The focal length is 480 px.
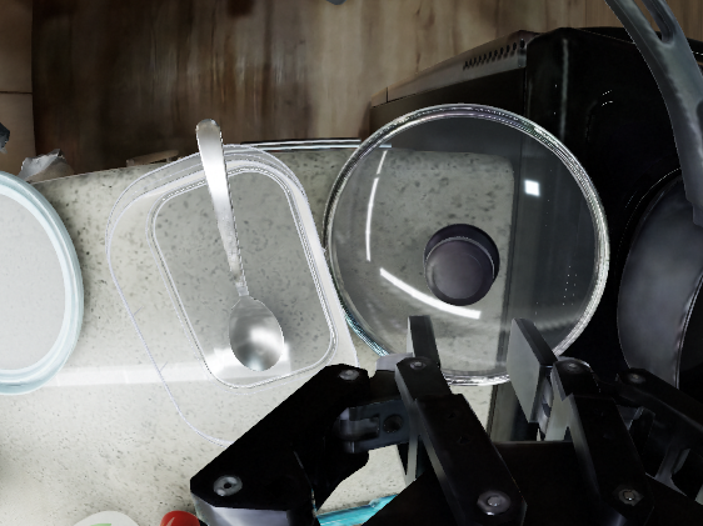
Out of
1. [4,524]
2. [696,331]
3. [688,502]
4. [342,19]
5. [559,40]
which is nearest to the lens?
[688,502]

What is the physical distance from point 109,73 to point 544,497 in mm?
1281

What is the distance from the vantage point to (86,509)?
1.264ft

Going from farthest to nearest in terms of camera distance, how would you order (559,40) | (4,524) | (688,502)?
1. (4,524)
2. (559,40)
3. (688,502)

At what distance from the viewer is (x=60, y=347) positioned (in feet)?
1.07

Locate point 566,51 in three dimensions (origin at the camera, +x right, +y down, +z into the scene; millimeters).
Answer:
(130, -138, 262)

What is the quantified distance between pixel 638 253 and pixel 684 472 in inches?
8.39

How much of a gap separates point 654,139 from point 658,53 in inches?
5.59

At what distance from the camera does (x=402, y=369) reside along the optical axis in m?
0.12

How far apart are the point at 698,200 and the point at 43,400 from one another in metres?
0.51

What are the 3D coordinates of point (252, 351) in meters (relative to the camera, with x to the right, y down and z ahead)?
(-0.076, 0.065, 0.350)

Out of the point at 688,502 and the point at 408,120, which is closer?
the point at 688,502

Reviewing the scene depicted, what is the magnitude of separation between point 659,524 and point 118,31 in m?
1.32

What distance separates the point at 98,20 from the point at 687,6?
1672 millimetres

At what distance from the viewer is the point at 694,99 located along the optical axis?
0.18 meters

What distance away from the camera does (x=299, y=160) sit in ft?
1.07

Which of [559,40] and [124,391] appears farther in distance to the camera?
[124,391]

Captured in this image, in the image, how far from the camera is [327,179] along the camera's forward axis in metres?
0.33

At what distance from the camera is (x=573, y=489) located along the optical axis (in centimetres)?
7.7

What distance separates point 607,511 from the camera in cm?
6.5

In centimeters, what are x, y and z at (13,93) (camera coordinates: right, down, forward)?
(-77.1, -42.1, 86.7)

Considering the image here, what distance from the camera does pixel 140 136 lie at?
1.10m

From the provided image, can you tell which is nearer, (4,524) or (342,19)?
(4,524)
